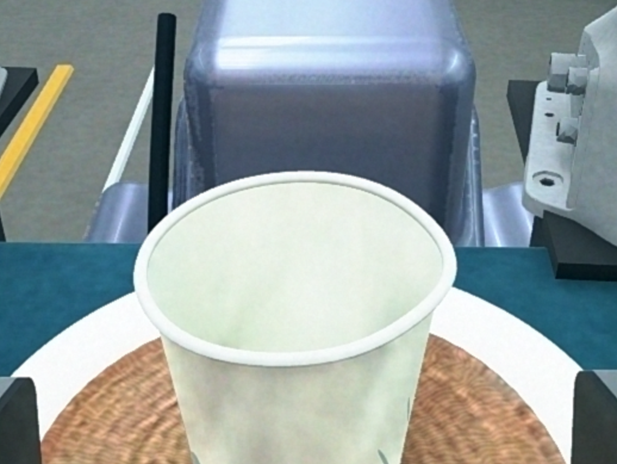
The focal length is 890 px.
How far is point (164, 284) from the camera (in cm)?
22.3
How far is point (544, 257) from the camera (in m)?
0.458
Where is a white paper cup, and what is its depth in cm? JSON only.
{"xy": [355, 290], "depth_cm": 24.9}
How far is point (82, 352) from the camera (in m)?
0.303
